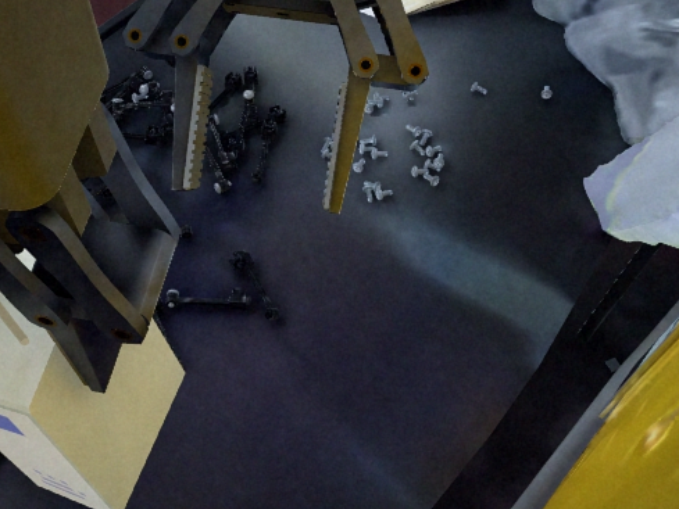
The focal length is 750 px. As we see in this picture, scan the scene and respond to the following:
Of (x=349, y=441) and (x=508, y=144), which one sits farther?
(x=508, y=144)

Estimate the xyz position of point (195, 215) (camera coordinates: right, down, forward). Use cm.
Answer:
(-9.3, -2.5, 47.9)

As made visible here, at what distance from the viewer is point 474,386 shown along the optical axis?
1.392 feet

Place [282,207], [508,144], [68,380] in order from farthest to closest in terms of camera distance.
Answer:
[508,144], [282,207], [68,380]

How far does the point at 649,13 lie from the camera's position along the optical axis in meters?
0.566

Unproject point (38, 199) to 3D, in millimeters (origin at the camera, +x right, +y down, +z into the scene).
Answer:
(-53, -10, 130)

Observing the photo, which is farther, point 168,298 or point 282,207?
point 282,207

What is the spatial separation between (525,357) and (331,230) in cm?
13.8

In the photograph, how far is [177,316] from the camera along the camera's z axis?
44.1cm

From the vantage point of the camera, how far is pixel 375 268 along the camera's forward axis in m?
0.462

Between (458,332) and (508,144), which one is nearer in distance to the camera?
(458,332)

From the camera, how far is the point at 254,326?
43.9 centimetres

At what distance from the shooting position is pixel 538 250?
18.60 inches

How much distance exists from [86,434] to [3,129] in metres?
0.161

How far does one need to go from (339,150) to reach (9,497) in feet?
0.827

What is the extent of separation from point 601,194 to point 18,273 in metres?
0.400

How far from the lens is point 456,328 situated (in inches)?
17.44

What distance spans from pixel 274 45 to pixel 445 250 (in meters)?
0.212

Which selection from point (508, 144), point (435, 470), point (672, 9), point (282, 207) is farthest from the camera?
point (672, 9)

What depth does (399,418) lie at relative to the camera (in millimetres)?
413

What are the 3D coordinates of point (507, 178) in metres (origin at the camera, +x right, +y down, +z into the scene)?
(0.108, -0.050, 0.501)

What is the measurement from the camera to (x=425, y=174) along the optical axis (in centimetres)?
49.7

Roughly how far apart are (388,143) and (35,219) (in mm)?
391
